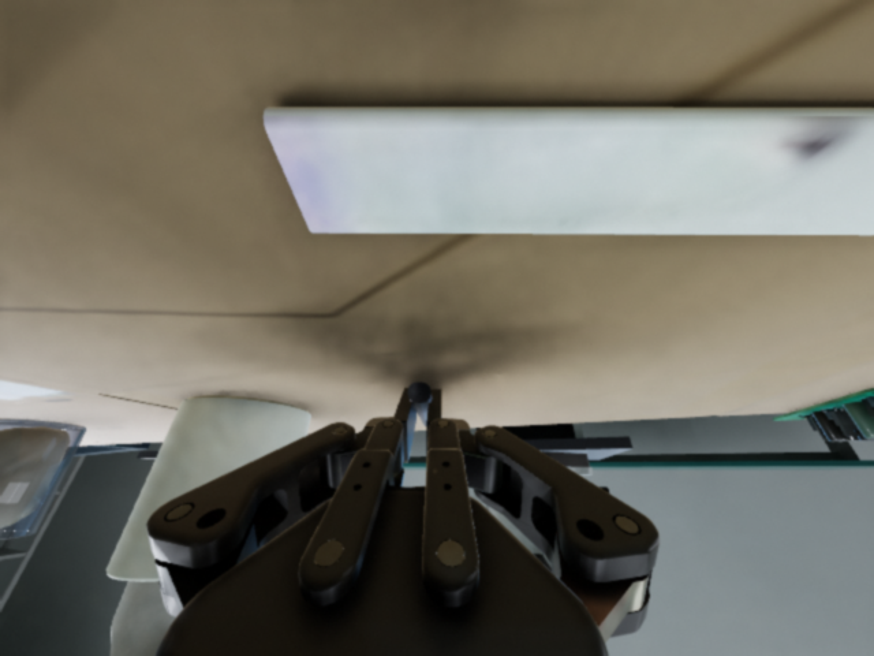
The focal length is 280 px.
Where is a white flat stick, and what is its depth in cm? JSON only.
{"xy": [710, 152], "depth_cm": 3.9}
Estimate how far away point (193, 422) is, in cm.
16.5
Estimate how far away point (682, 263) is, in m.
0.066
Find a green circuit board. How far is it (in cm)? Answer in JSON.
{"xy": [837, 425], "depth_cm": 17.9}
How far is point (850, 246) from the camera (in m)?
0.061
